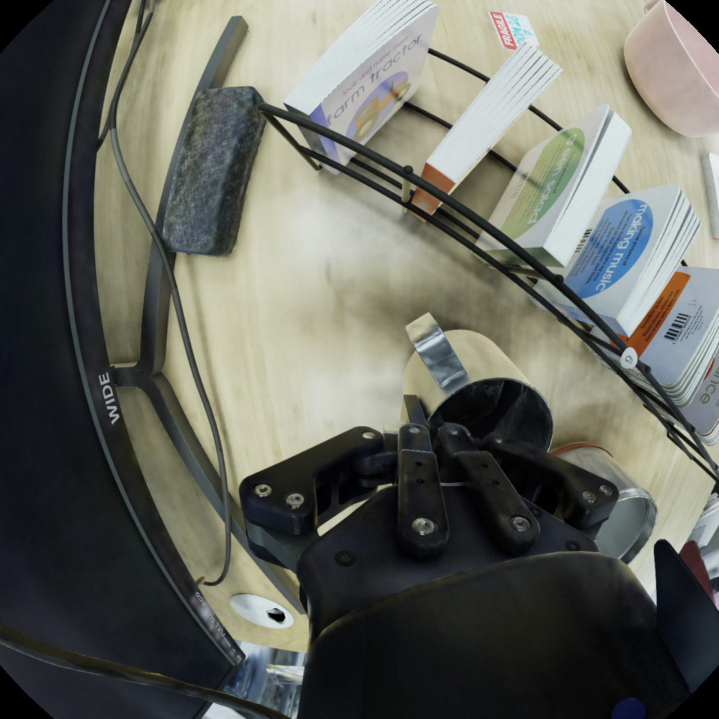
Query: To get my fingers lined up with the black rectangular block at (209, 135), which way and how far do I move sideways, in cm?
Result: left 13.1 centimetres
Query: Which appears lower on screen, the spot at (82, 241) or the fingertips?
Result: the fingertips
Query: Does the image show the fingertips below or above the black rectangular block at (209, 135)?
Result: below
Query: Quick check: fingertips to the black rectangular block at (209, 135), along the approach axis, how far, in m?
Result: about 0.043 metres
